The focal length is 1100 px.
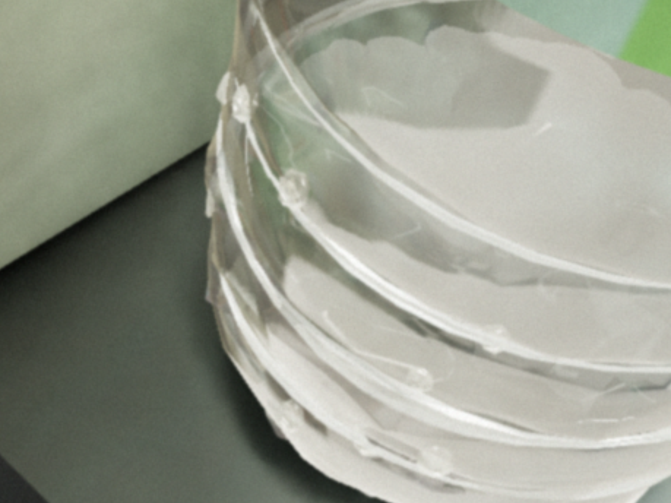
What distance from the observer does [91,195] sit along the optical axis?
14.7 centimetres

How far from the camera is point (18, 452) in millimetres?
128

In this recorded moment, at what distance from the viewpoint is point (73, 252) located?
5.84 inches

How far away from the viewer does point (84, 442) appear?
13.1 cm

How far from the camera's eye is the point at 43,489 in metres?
0.126

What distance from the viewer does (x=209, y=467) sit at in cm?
13.1

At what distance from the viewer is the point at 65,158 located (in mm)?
138

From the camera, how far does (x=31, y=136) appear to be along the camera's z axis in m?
0.130

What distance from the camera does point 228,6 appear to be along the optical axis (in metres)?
0.145
